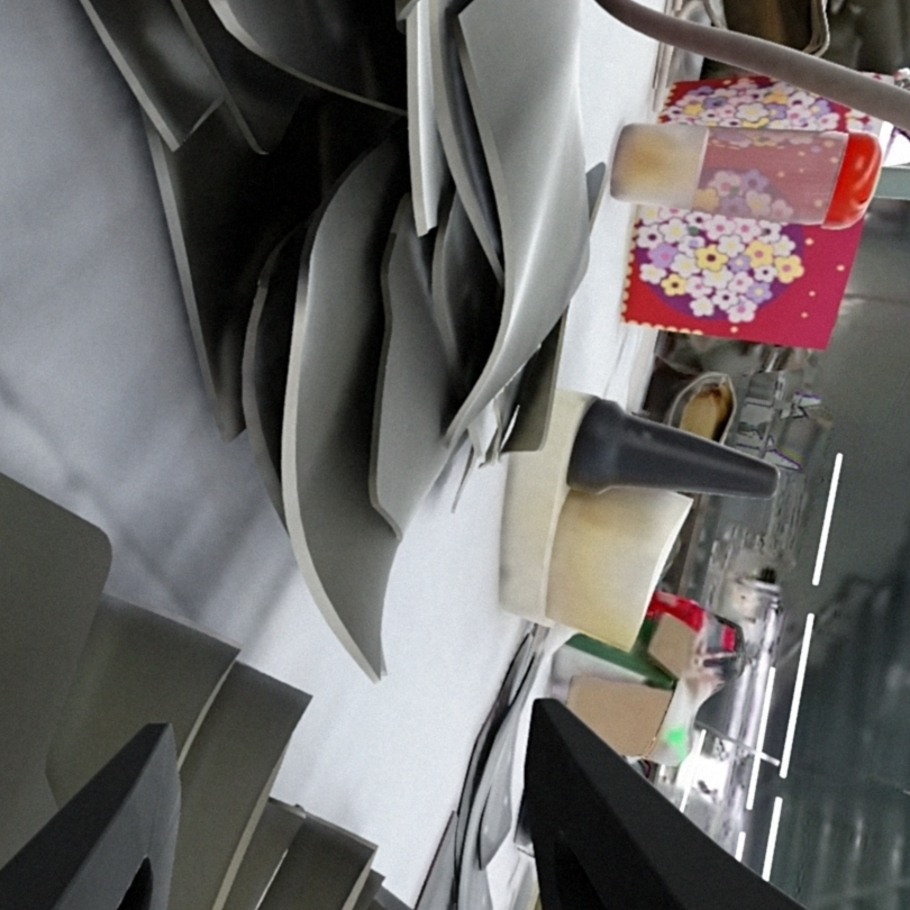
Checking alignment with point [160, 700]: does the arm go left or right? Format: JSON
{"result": "left"}

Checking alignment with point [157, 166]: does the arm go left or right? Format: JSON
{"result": "left"}

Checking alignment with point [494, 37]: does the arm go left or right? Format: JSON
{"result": "right"}

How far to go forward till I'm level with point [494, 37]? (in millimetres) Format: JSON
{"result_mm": 128}

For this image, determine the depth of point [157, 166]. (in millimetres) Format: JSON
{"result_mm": 163}

